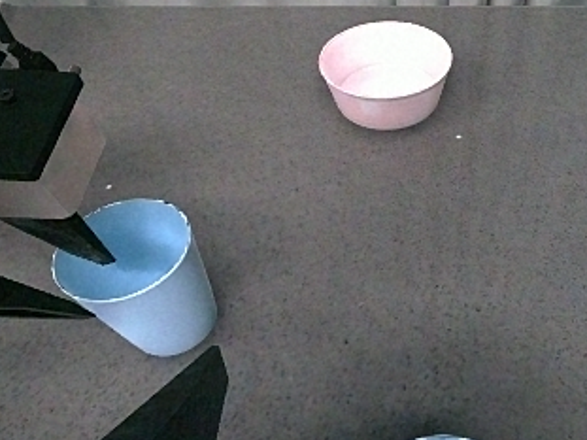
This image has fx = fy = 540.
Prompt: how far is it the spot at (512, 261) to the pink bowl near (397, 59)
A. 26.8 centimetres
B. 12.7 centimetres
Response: A

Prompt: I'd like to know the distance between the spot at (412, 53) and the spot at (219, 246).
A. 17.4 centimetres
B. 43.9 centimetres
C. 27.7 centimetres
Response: C

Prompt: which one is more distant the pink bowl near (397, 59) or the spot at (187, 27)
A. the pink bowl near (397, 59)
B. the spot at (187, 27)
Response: B

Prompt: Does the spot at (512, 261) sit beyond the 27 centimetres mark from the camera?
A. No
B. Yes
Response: B

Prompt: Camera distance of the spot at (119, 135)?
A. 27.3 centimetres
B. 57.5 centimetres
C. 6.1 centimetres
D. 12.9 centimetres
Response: B

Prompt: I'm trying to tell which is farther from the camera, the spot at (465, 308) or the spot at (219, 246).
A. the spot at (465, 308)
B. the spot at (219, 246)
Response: B

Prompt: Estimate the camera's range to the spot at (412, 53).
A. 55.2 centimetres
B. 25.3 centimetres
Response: A

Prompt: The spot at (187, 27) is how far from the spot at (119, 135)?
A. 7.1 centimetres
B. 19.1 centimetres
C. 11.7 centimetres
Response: B

